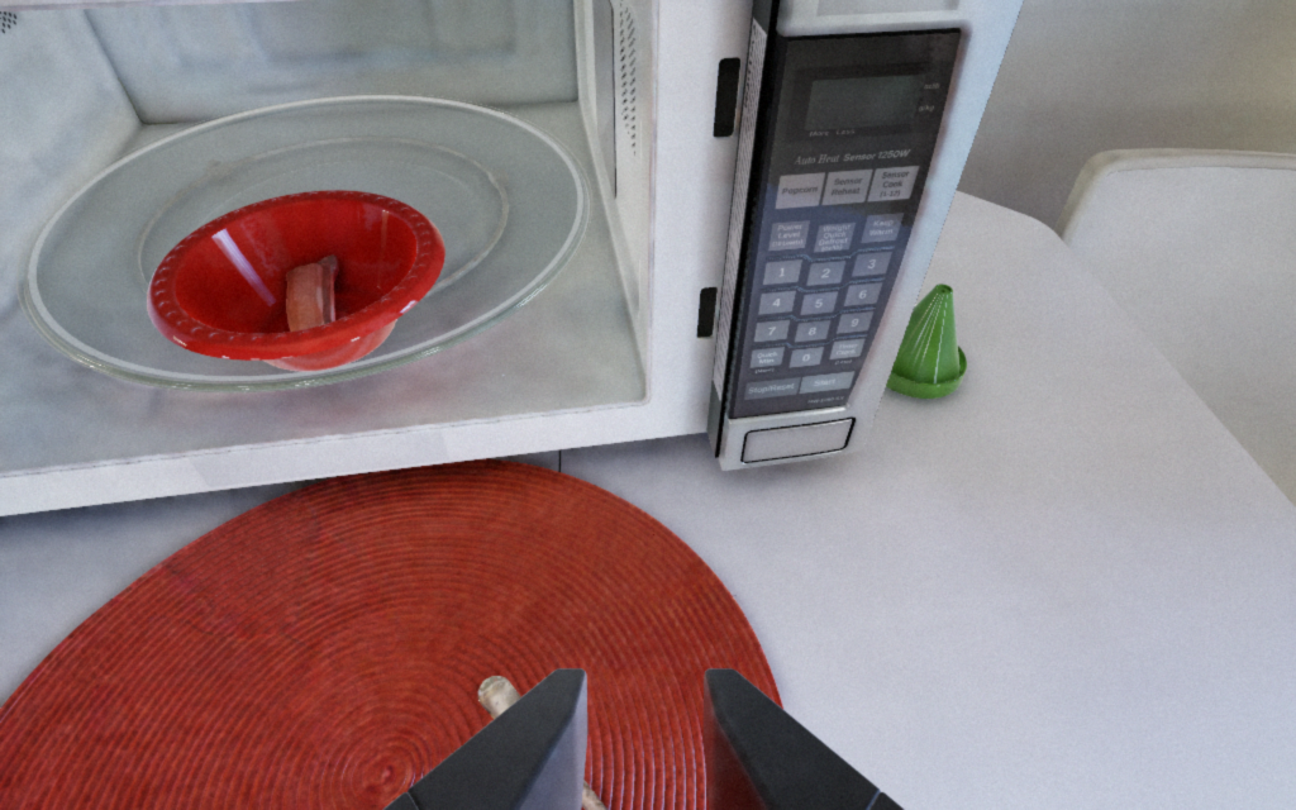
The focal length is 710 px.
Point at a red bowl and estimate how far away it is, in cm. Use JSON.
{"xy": [386, 251], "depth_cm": 42.3}
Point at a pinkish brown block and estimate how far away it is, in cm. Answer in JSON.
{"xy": [304, 290], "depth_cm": 40.6}
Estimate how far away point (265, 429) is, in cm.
38.7
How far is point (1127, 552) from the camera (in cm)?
40.7
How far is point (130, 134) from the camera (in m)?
0.62
